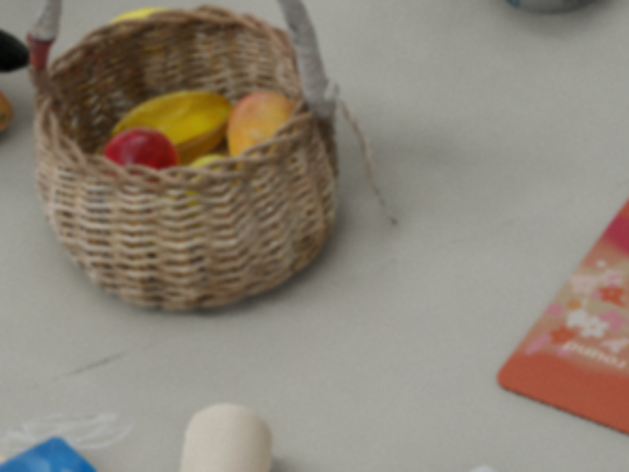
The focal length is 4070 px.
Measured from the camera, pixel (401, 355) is 2.71 metres away.
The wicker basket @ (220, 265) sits 2.73 metres from the camera.
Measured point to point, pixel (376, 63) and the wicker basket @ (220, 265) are 0.27 metres apart.
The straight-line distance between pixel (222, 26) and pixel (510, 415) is 0.46 metres.
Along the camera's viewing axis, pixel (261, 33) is 2.81 metres out.
